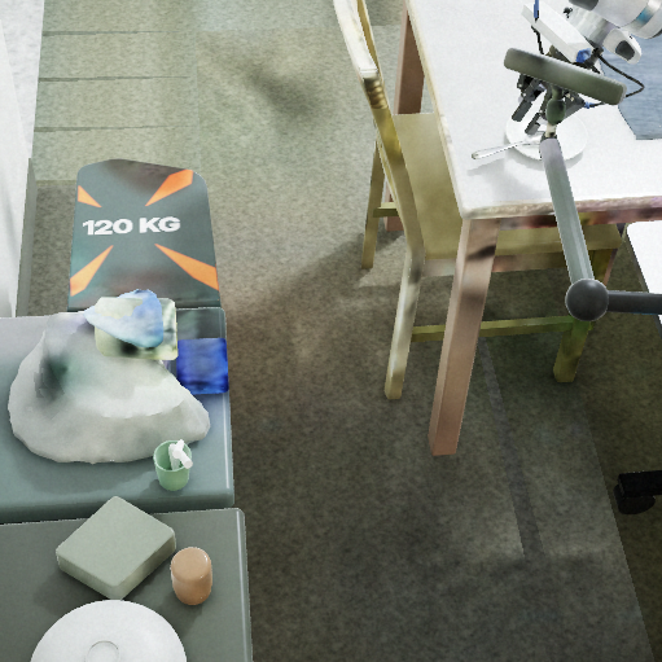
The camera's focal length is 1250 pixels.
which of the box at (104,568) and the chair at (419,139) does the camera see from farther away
The chair.
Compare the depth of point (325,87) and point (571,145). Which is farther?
Point (325,87).
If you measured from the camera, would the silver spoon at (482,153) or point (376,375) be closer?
The silver spoon at (482,153).
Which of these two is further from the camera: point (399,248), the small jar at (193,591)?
Point (399,248).
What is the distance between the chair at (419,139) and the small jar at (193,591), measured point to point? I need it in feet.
Approximately 3.7 ft.
